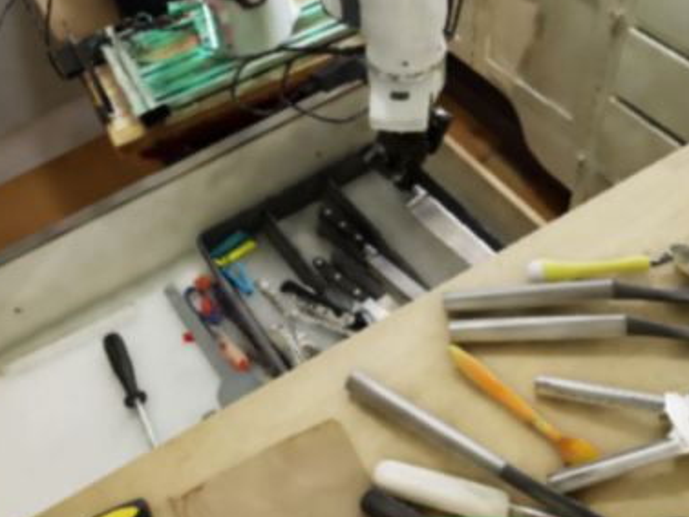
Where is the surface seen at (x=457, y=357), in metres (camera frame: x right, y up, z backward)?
(0.103, -0.091, -0.682)

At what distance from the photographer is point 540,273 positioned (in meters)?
0.727

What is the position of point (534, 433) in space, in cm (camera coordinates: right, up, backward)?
(16.6, -15.4, -65.8)

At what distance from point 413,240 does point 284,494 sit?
479 millimetres

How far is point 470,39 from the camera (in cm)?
180.0

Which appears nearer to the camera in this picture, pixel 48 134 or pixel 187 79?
pixel 187 79

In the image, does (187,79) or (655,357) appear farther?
(187,79)

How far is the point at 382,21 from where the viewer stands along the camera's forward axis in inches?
29.11

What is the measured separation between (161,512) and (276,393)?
150mm

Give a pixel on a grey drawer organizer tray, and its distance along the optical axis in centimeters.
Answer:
(298,211), 107.5 centimeters

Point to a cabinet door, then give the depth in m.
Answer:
(547, 22), 1.550 m

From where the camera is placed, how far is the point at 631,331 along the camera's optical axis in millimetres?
685

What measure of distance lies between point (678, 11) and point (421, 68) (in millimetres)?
690

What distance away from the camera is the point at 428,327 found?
0.727 meters

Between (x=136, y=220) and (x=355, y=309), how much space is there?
32.0 centimetres

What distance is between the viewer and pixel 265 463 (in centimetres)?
65.4

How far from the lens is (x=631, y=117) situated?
4.809 feet

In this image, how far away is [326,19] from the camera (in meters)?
1.291

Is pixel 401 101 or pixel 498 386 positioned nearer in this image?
pixel 498 386
